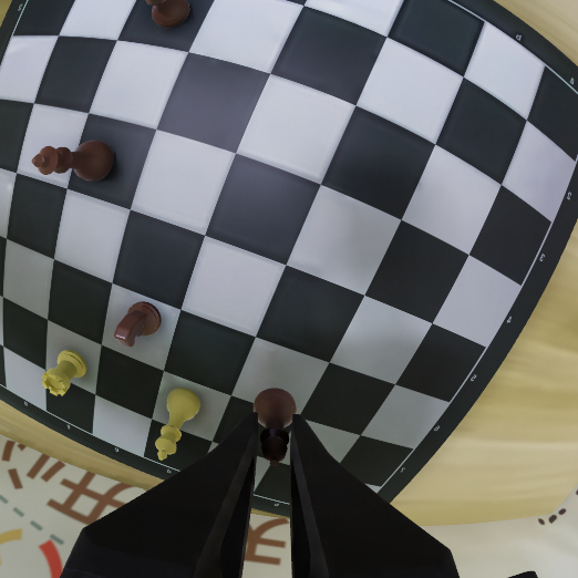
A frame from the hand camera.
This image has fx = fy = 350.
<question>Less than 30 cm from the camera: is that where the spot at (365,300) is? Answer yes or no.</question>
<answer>yes</answer>
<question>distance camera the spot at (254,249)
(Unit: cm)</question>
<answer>I'd estimate 14.4 cm.</answer>
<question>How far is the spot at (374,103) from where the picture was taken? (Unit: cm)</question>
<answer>Approximately 12.3 cm.</answer>
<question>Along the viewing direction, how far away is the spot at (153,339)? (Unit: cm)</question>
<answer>The camera is 15.8 cm from the spot at (153,339).</answer>
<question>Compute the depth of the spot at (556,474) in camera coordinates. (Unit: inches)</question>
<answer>8.7 in or so.</answer>
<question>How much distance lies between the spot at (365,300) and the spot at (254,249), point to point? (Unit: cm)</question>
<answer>Looks like 5.3 cm.</answer>
